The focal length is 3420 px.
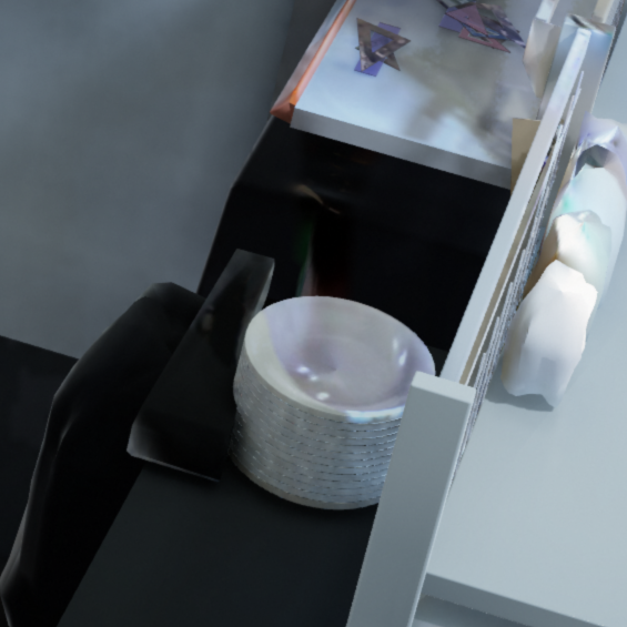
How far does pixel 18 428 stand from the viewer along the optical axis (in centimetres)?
480.9

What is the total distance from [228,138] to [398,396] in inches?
59.50

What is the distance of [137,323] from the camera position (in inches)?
158.38

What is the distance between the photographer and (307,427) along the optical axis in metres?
3.664

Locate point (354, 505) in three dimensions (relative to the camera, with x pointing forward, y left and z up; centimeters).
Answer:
(371.7, -4.5, -20.9)

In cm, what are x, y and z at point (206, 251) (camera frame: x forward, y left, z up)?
(527.2, 16.4, 9.6)

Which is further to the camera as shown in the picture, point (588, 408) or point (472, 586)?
point (588, 408)

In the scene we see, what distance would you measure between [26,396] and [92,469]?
1074mm

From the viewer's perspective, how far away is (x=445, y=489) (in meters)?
3.126

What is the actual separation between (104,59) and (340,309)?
1408 millimetres

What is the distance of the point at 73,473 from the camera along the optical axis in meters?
3.825

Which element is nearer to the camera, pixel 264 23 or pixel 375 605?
pixel 375 605

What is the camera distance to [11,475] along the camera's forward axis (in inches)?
185.09

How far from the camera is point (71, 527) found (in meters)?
3.857

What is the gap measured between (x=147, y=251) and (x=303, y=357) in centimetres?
154.3

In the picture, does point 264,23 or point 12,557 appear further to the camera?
point 264,23

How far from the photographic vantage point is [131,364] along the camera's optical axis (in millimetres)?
3937
